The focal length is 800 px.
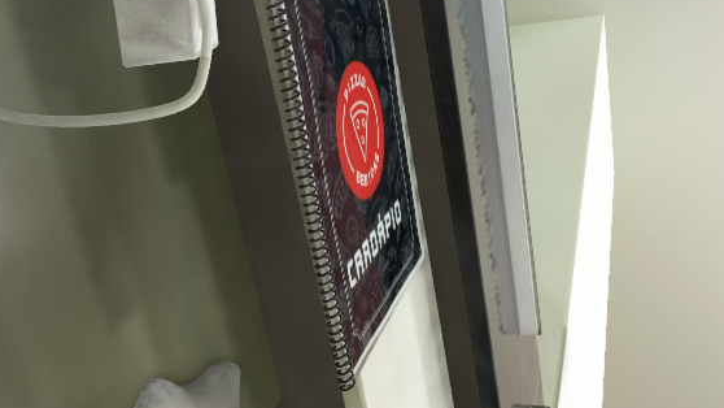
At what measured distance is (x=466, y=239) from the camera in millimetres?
726

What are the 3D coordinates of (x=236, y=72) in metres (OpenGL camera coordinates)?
(-0.131, 0.138, -0.837)

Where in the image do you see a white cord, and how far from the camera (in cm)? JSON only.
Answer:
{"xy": [205, 50], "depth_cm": 29.3}

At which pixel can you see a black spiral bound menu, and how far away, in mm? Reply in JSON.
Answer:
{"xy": [358, 151], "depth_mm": 595}

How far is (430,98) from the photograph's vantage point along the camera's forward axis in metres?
0.786

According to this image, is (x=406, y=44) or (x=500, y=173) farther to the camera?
(x=500, y=173)

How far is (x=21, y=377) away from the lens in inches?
19.88

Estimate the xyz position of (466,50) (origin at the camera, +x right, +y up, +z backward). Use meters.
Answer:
(0.093, 0.137, -0.715)

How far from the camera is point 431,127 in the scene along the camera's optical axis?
799 mm

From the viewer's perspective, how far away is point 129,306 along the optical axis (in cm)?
61.2

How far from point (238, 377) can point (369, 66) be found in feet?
1.036

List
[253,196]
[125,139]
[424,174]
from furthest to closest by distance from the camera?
[253,196] → [424,174] → [125,139]

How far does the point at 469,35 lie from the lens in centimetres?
72.8

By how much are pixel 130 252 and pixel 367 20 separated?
0.844ft

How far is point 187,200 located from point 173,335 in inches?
4.59

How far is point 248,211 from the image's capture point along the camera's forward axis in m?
0.908

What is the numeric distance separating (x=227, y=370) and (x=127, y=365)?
134 millimetres

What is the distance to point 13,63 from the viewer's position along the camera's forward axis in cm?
51.0

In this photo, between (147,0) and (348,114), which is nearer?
(147,0)
